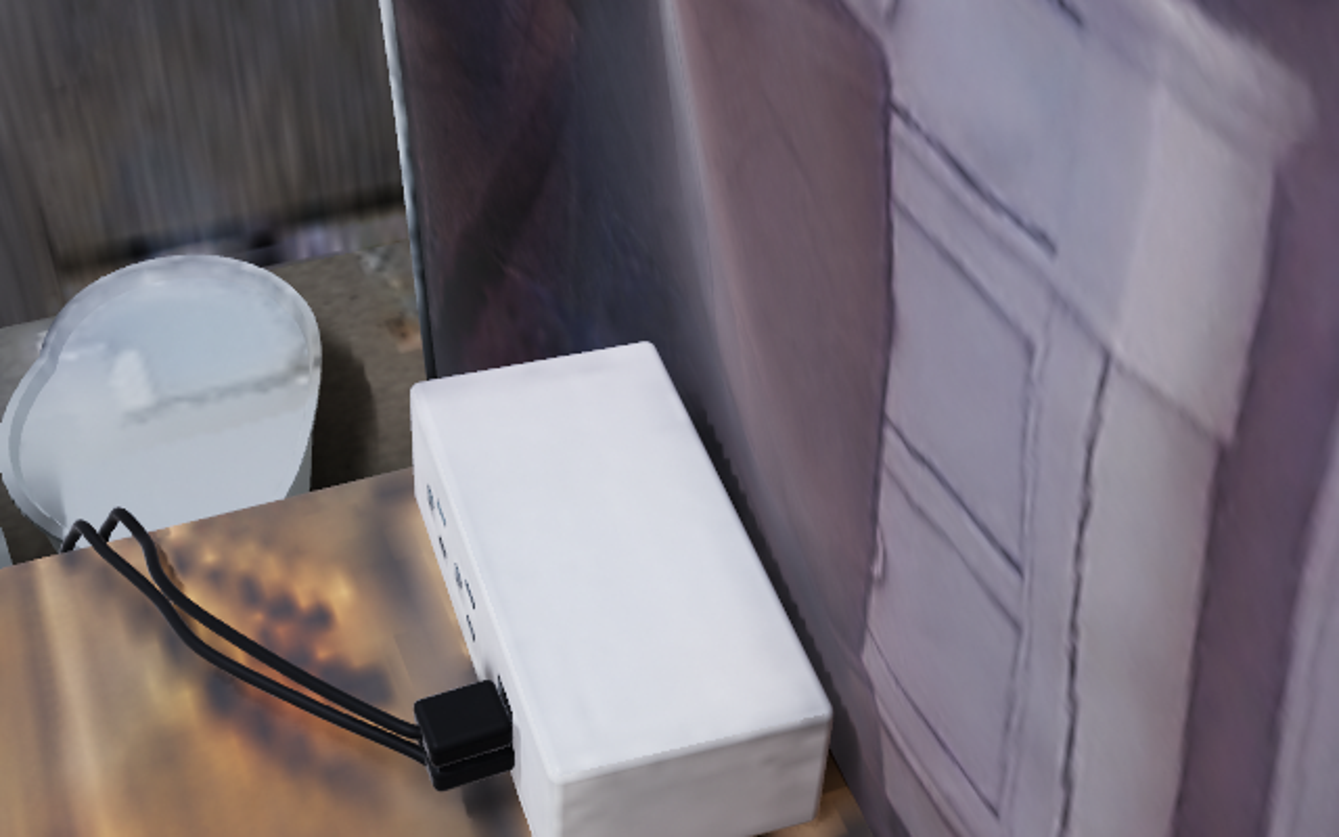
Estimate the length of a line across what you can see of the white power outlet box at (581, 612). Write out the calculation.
True size ≈ 7.9 cm
Endpoints: (468, 652), (757, 553)
Size in the image = sqrt((757 - 468)^2 + (652 - 553)^2) = 305 px
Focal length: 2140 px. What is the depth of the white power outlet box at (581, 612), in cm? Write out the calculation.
Depth = focal length * true size / size in the image = 2140 * 7.9 / 305 = 55.4 cm
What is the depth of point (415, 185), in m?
0.77
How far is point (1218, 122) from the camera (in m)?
0.29
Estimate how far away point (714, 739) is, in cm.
49.7
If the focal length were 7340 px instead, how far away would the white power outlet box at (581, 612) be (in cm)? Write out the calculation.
Depth = focal length * true size / size in the image = 7340 * 7.9 / 305 = 190.1 cm
